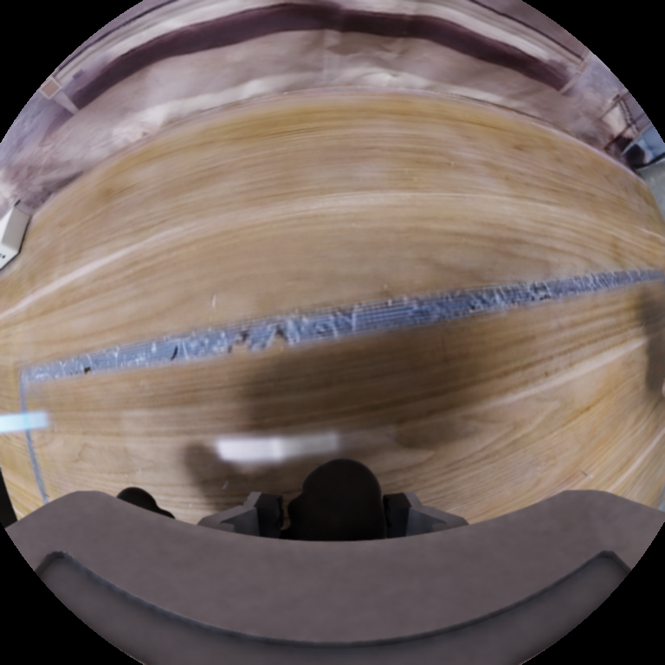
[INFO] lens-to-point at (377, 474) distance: 161 millimetres
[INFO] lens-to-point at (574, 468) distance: 157 millimetres
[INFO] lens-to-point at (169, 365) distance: 170 millimetres
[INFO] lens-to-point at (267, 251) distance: 181 millimetres
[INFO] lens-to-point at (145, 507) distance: 97 millimetres
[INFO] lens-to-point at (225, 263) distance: 180 millimetres
